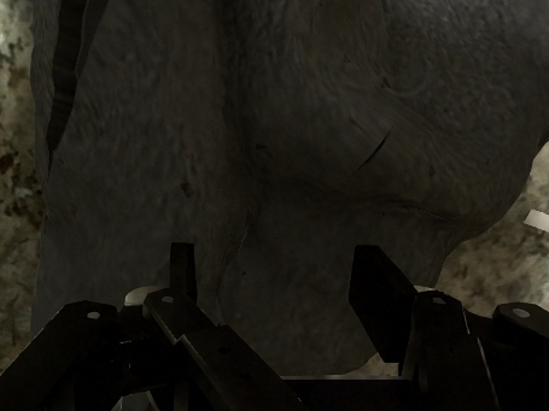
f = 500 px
Please tell me the depth of point x=177, y=275 as seen from the camera. [centimetres] Round it. Number only. Answer: 14
Can you tell if point x=19, y=395 is closer to the camera than point x=50, y=121? Answer: Yes
Depth estimate for point x=482, y=312, please. [centimetres] Round it. Number only. Answer: 29
Point x=374, y=264 nearer to the lens than point x=542, y=280? Answer: Yes
Where along the depth axis is point x=57, y=344, counting from the camera in centimetres? Round it. Number only. Answer: 10
how far is point x=177, y=275 from point x=50, y=121 in real life
[centimetres] Round it. Number only. Answer: 7
